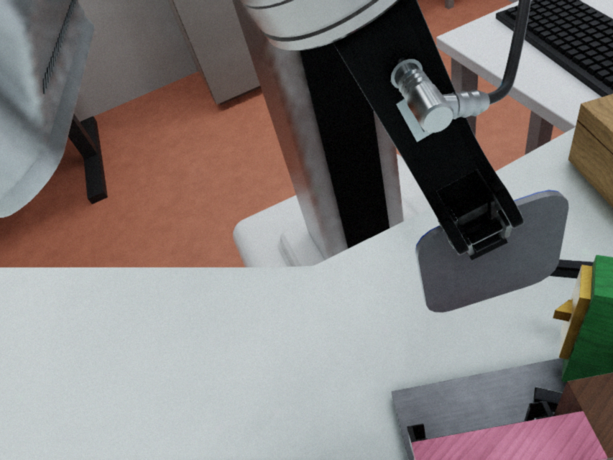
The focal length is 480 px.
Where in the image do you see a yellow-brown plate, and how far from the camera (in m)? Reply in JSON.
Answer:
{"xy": [583, 277], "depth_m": 0.299}

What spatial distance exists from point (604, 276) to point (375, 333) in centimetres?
19.8

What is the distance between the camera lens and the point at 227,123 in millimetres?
2088

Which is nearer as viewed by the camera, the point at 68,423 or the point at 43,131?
the point at 43,131

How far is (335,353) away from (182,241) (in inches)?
51.79

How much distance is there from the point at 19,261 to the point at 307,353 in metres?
1.735

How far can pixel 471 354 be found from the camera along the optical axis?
40.7cm

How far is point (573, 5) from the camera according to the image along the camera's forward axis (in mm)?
911

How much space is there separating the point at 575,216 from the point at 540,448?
305 millimetres

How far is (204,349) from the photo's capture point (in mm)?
465

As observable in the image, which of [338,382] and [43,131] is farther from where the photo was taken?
[338,382]

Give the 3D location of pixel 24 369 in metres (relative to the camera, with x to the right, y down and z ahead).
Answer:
(-0.298, 0.148, 0.496)

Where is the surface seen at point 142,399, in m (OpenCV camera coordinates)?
(-0.153, 0.158, 0.444)

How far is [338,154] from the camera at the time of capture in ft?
2.541

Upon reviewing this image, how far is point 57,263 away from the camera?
68.24 inches

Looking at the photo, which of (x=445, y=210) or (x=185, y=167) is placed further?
(x=185, y=167)

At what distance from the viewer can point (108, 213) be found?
6.099 feet

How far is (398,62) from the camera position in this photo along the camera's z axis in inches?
5.39
